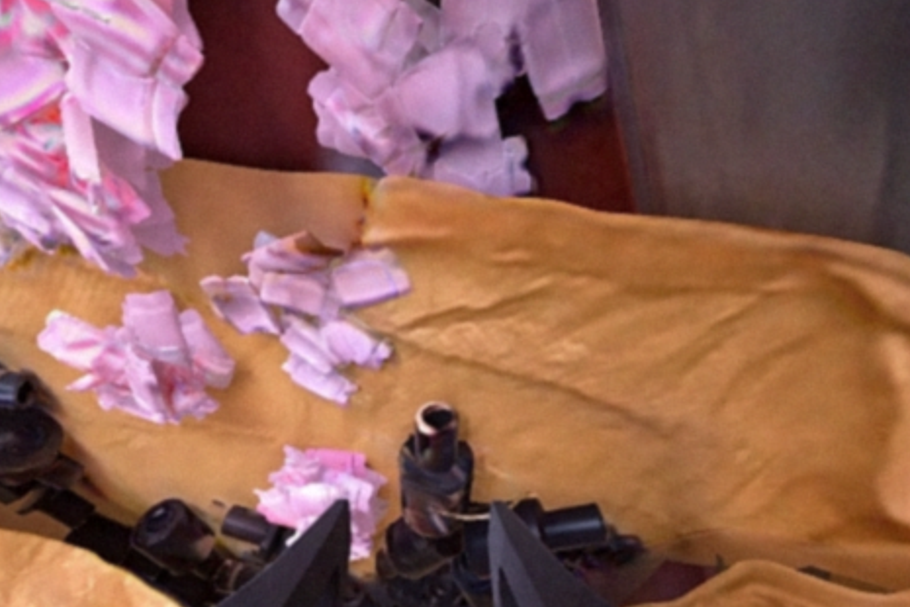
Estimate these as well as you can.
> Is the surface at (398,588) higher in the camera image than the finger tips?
no
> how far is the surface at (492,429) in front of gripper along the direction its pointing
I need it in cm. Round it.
4
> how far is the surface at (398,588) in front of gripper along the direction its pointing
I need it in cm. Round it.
7
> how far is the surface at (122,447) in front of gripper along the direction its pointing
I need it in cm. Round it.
8
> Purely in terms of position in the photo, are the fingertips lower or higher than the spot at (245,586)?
higher
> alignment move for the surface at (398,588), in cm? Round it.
1 left / 11 down
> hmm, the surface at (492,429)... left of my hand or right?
right
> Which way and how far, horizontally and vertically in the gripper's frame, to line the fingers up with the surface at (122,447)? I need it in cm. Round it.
14 left / 4 down
